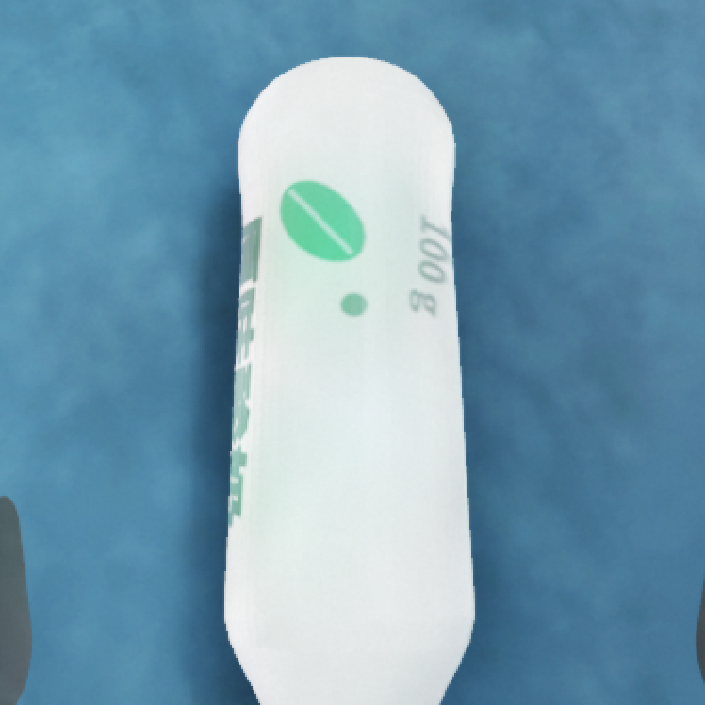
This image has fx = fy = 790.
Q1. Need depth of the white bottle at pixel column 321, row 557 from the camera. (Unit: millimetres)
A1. 110 mm

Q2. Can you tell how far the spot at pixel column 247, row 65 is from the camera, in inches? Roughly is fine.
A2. 7 in

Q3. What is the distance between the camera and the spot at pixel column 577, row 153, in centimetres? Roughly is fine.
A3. 17 cm

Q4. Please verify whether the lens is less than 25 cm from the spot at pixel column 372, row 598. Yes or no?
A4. Yes

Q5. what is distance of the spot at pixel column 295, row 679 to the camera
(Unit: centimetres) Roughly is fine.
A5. 11 cm

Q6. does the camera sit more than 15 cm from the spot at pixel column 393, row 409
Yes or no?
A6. No

